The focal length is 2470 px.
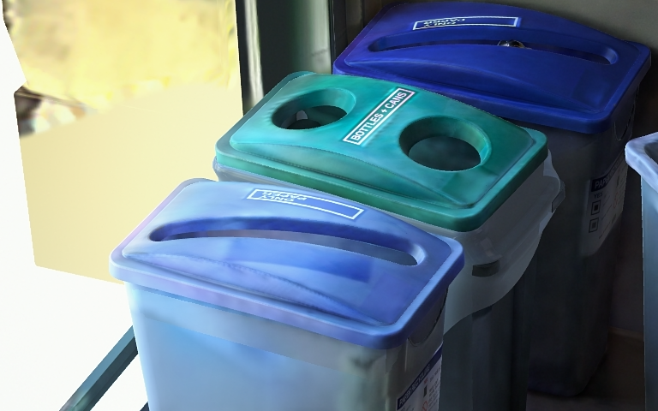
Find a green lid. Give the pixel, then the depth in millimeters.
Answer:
(349, 154), 3970 millimeters

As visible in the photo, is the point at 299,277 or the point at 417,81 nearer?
the point at 299,277

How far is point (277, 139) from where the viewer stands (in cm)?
405.2

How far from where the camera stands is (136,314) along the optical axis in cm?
389.2

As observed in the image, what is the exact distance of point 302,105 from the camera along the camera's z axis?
4.186 metres

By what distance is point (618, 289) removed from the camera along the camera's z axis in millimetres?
4685

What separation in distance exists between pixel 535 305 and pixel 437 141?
1.419ft

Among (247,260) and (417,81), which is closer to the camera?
(247,260)

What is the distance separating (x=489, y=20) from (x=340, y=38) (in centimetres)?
29.0

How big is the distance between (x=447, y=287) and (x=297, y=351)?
251 millimetres

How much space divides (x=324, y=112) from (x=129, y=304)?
0.589 metres

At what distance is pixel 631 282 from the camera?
466.4cm

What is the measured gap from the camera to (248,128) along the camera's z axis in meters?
4.124

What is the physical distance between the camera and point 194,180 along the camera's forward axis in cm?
403.0

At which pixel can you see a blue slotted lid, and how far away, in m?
(284, 275), 3.718 m

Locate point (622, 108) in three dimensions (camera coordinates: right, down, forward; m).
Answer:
(0.503, -0.167, 4.240)

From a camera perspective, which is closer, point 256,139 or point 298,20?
point 256,139

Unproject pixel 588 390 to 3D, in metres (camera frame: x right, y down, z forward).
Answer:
(0.478, 0.342, 4.564)

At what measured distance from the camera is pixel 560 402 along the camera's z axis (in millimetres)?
4537
